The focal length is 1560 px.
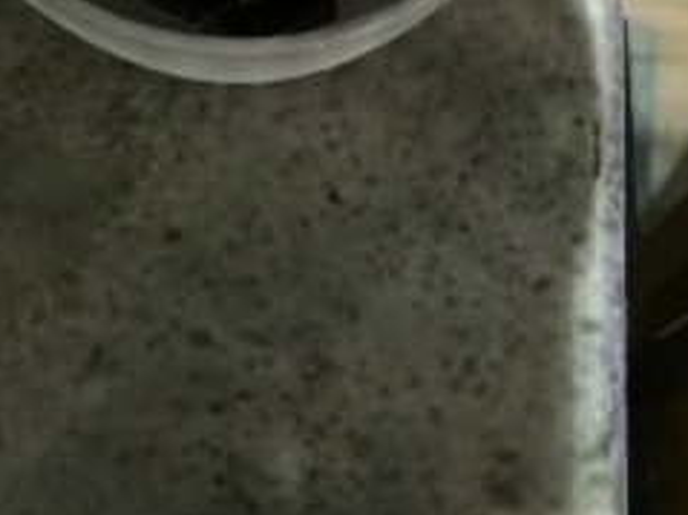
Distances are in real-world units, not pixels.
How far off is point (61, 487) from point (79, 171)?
0.085m

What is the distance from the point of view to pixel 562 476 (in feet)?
1.410

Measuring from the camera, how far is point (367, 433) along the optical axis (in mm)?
429

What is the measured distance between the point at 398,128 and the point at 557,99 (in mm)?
48

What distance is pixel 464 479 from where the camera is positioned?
42.8 centimetres

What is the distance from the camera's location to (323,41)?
14.59 inches

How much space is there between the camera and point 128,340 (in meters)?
0.431

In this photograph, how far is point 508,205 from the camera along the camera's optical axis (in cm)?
44.8

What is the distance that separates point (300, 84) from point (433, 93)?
0.038 metres

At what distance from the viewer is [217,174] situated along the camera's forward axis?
44.4cm

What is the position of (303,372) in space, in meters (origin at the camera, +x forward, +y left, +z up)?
(0.432, 0.010, -0.031)

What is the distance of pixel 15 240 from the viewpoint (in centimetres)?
43.6

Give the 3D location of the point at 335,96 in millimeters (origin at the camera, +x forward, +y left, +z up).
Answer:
(453, 2, 47)

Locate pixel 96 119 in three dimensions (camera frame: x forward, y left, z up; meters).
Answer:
(0.446, 0.067, 0.039)

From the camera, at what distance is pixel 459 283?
17.38 inches
